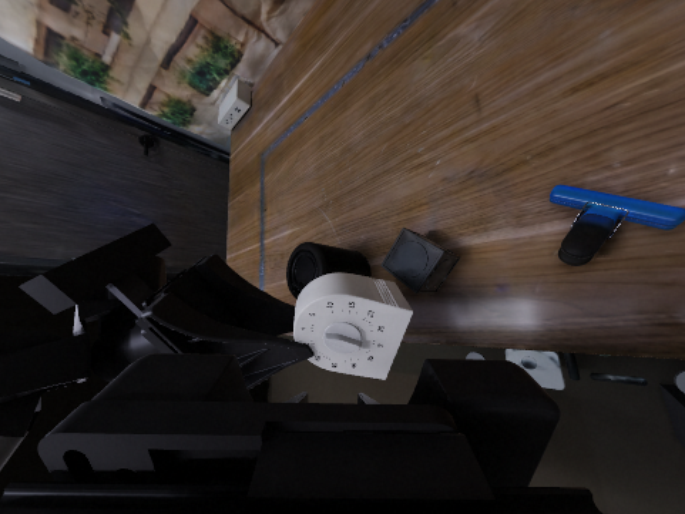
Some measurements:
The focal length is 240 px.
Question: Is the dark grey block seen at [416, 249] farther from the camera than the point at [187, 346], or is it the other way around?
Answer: the dark grey block seen at [416, 249]

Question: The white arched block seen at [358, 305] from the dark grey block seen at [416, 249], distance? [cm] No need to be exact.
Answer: 11 cm

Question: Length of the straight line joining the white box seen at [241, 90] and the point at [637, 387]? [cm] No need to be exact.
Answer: 149 cm

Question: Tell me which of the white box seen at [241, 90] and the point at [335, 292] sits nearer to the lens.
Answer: the point at [335, 292]

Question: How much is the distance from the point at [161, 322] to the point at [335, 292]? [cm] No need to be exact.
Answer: 12 cm

